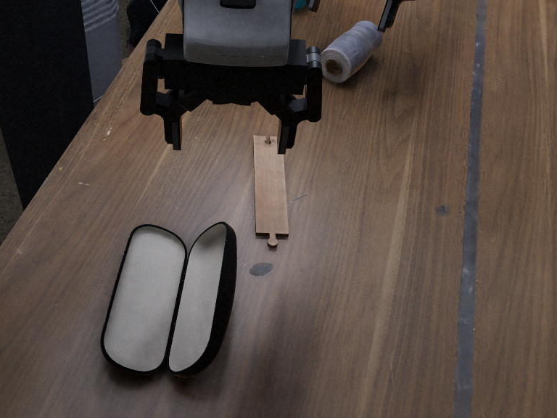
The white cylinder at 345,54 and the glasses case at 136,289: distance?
0.423 m
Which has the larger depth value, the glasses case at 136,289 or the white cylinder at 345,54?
the white cylinder
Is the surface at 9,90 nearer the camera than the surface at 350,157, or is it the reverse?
the surface at 350,157
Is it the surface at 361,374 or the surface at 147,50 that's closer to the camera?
the surface at 147,50
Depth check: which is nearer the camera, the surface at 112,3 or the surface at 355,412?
the surface at 355,412
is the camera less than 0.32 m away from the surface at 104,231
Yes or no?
no
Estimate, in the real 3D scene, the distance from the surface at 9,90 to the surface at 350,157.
0.750 m
